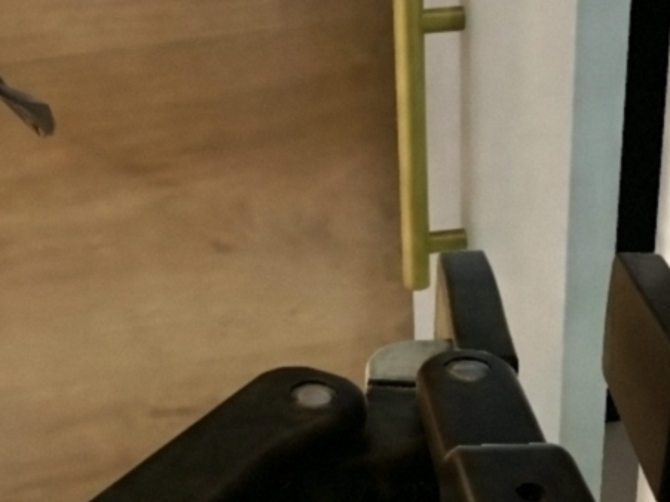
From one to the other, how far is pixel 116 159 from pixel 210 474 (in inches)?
23.87

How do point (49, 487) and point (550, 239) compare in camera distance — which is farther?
point (49, 487)

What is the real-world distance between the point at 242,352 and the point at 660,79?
348 mm

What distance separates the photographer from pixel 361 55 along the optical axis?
0.68 m

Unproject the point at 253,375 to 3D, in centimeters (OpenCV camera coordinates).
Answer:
(-6.0, 9.0, 76.4)

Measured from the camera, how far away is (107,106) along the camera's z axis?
673mm

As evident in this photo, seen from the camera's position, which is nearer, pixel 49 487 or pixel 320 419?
pixel 320 419

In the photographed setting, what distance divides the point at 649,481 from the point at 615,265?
0.04m

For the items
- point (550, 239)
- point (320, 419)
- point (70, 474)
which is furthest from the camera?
point (70, 474)

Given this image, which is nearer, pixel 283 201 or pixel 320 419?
pixel 320 419

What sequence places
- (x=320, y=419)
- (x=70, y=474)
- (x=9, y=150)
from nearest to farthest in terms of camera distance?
1. (x=320, y=419)
2. (x=9, y=150)
3. (x=70, y=474)

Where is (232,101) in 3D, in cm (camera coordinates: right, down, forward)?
(-6.6, -9.7, 68.2)

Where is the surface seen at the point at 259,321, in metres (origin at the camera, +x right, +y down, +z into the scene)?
(-0.054, 0.050, 0.748)

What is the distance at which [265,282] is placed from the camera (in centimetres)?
73.6

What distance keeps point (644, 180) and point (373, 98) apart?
190 millimetres

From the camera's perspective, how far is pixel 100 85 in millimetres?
667

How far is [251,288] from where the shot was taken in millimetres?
737

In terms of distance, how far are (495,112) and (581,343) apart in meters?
0.10

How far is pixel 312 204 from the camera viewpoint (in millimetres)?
717

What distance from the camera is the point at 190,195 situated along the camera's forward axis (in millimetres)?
704

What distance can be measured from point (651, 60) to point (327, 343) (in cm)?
31.4

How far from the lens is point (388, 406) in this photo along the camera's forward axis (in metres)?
0.12

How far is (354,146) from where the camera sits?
2.310 ft
